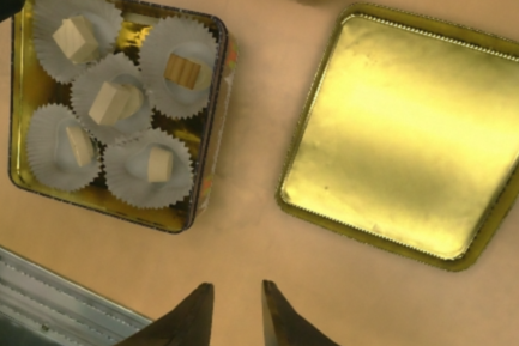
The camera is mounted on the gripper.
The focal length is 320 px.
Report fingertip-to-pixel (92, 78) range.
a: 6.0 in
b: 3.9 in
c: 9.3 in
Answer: c
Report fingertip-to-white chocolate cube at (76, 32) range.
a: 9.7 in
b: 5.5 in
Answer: a
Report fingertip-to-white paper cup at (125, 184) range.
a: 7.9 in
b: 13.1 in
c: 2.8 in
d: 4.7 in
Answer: a
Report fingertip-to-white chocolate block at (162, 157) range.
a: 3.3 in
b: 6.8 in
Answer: b
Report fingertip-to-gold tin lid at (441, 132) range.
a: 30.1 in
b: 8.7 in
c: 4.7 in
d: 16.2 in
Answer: b
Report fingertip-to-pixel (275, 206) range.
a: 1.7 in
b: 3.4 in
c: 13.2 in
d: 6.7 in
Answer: d
